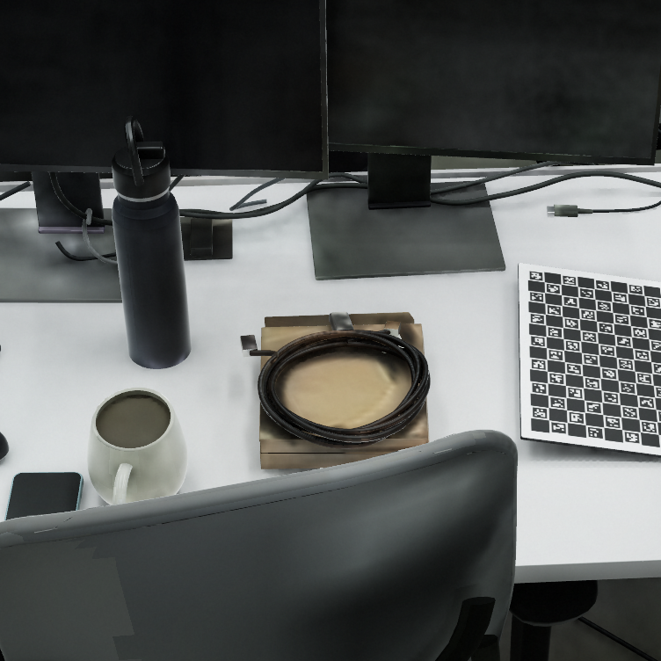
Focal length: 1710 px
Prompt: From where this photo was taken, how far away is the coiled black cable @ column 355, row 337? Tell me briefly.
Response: In camera coordinates, the coiled black cable @ column 355, row 337 has a depth of 1.9 meters.

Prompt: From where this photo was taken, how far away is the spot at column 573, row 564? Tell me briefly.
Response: In camera coordinates, the spot at column 573, row 564 has a depth of 1.7 meters.

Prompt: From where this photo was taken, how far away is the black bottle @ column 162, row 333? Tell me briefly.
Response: In camera coordinates, the black bottle @ column 162, row 333 has a depth of 1.9 meters.

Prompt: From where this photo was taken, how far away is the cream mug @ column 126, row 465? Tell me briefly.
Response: In camera coordinates, the cream mug @ column 126, row 465 has a depth of 1.7 meters.

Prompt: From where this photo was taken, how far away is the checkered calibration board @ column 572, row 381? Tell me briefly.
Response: In camera coordinates, the checkered calibration board @ column 572, row 381 has a depth of 1.9 meters.

